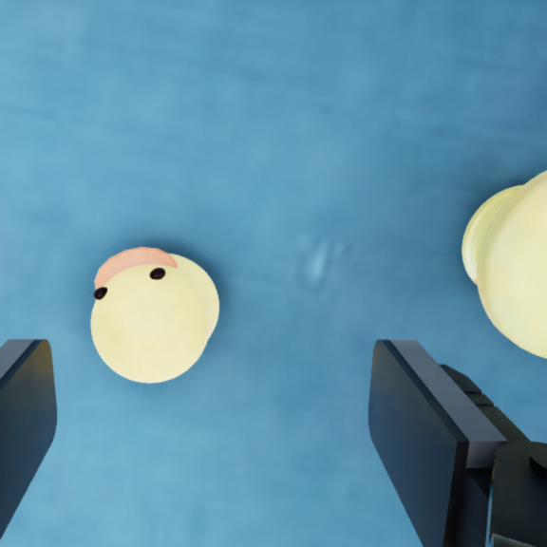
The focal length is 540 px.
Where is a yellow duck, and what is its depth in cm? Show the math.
Position in the image: (132, 335)
Endpoints: (149, 382), (160, 249)
Apparent size = √((160 − 149)² + (382 − 249)²) = 133 px
Physical size ≈ 3.3 cm
Depth = focal length × physical size ÷ apparent size = 540 × 3.3 ÷ 133 = 13.4 cm
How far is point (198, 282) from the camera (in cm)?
14.0
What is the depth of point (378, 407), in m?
0.10
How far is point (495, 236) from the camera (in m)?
0.12
